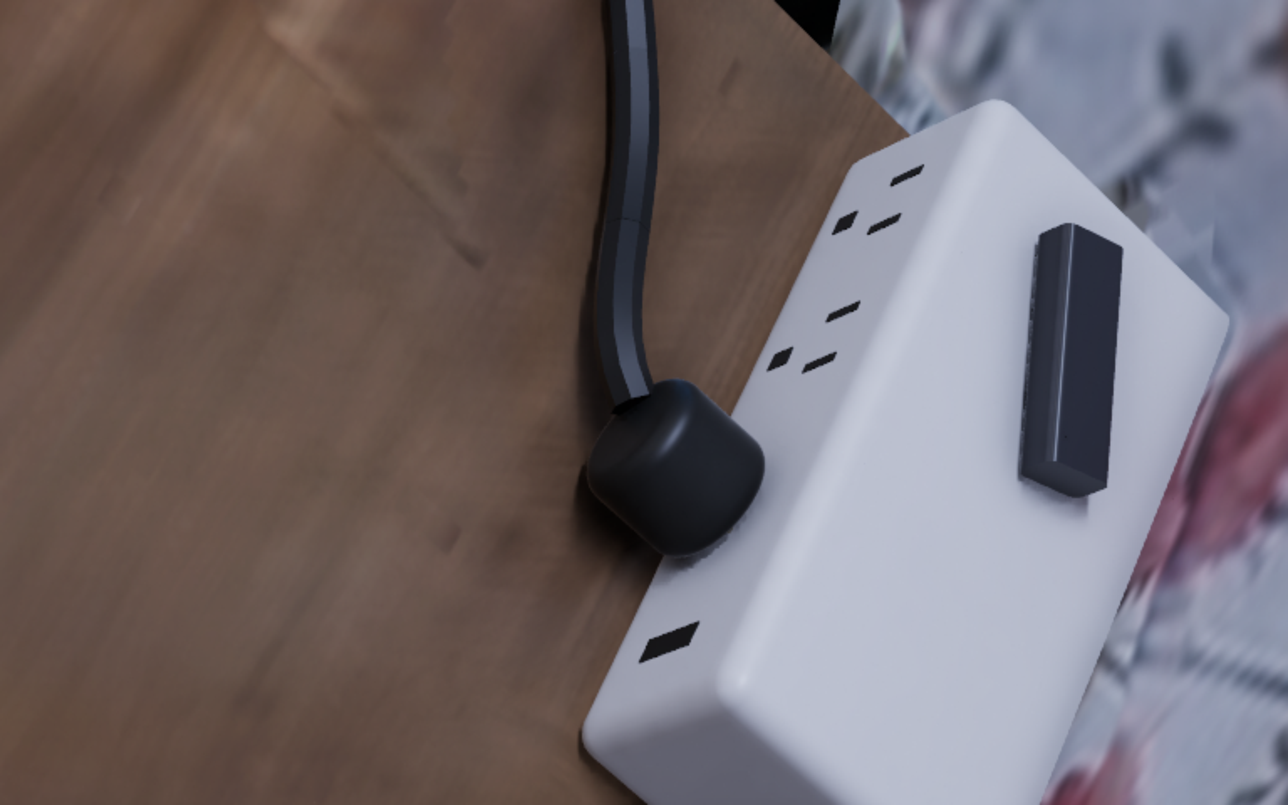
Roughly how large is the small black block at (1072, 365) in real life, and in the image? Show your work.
Physical size ≈ 4.7 cm
Opposite edges: (1063, 492), (1082, 226)
Size in the image = √((1082 - 1063)² + (492 - 226)²) = 267 px
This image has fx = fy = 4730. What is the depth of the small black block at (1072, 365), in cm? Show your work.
Depth = focal length × physical size / size in the image = 4730 × 4.7 / 267 = 83.3 cm
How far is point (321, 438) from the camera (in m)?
0.767
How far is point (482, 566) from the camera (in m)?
0.780
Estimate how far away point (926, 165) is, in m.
0.830
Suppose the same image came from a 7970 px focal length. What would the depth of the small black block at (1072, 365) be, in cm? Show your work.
Depth = focal length × physical size / size in the image = 7970 × 4.7 / 267 = 140.3 cm
